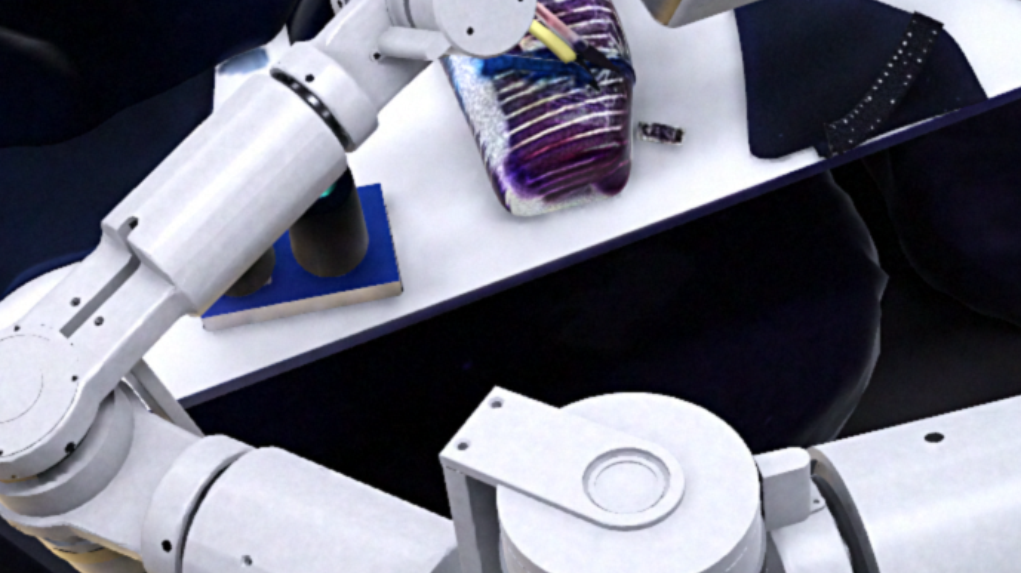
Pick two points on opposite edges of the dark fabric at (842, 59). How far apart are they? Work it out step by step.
Actual span ≈ 16.5 cm
Edge pixels: (745, 96), (941, 22)
Span in the image = sqrt((941 - 745)^2 + (96 - 22)^2) = 210 px
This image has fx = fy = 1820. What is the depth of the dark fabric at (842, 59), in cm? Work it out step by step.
Depth = focal length * actual span / span in the image = 1820 * 16.5 / 210 = 143.0 cm
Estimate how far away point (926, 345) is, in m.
2.12
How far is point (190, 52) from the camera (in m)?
1.40
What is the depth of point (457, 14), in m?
0.96
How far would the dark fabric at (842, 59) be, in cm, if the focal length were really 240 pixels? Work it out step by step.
Depth = focal length * actual span / span in the image = 240 * 16.5 / 210 = 18.9 cm
